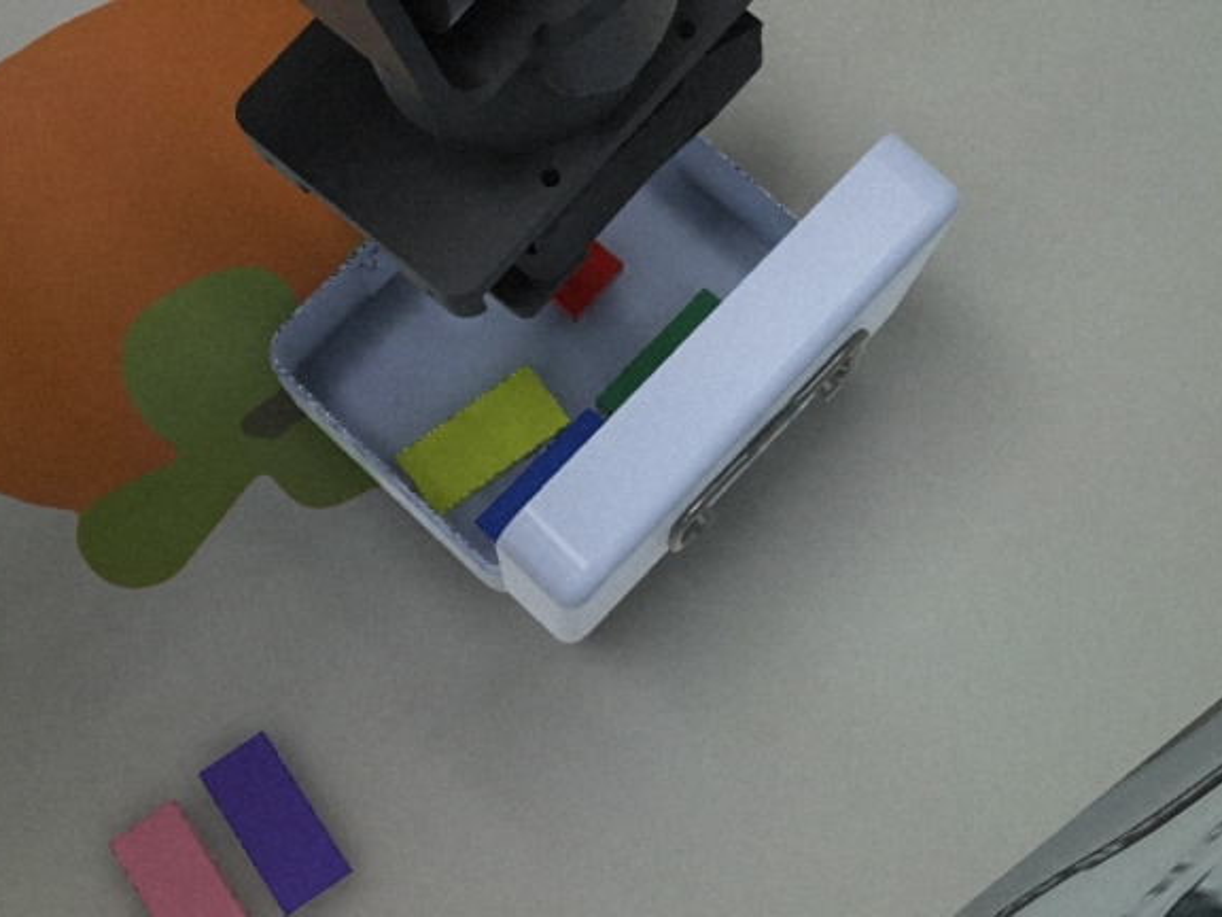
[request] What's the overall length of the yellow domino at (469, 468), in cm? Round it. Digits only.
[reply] 4
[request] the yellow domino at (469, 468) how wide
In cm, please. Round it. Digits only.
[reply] 2
